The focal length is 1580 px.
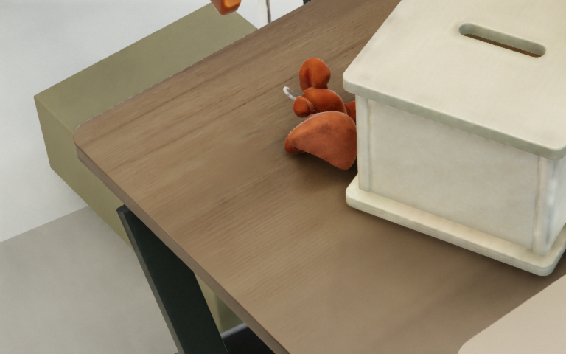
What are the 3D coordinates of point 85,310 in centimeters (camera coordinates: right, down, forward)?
(-24.3, 16.5, 195.0)

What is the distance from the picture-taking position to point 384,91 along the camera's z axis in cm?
96.5

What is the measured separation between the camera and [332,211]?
3.446 feet

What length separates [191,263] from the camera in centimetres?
103.5

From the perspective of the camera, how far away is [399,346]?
3.169 feet

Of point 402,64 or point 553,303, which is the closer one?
point 553,303

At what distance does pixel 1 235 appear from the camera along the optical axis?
2.053 meters

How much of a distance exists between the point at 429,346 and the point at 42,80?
4.593 ft

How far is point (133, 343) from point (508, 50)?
3.332ft

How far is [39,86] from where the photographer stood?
2.263 metres

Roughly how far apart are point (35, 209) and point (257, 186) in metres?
1.060

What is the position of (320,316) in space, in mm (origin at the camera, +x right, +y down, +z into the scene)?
(24, 87, 987)

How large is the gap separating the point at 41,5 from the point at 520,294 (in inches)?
60.53

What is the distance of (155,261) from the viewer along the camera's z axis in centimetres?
110.7

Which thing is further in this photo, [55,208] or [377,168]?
[55,208]

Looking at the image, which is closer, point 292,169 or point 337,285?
point 337,285

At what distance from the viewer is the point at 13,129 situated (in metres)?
2.201
